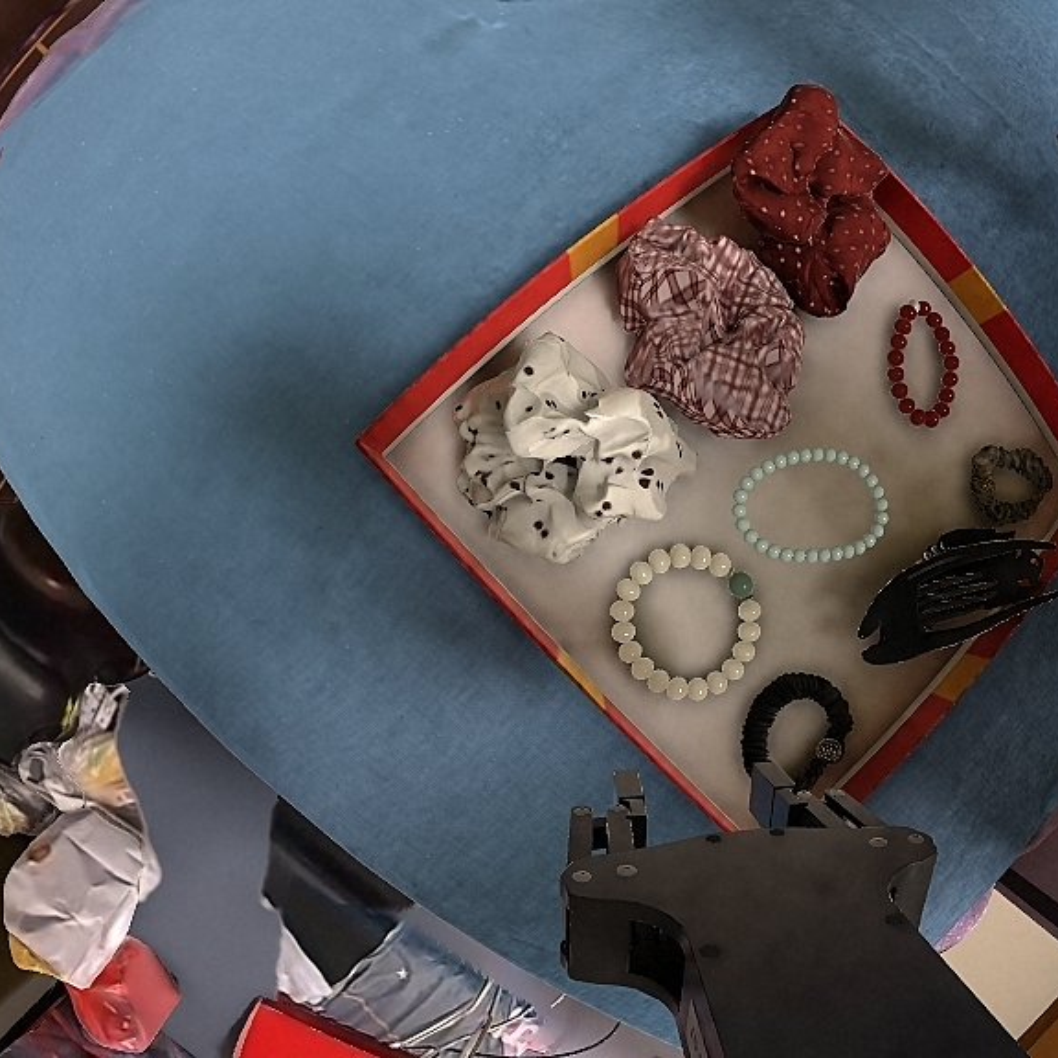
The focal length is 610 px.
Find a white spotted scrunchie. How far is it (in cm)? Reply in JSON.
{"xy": [533, 425], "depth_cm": 19.9}
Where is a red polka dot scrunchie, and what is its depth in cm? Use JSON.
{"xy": [805, 155], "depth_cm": 20.4}
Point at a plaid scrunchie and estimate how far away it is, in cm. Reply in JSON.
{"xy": [742, 371], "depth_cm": 22.8}
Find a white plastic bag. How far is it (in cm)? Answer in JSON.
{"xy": [78, 908], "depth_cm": 41.7}
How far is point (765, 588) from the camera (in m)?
0.261
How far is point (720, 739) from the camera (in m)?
0.262
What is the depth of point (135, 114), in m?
0.259
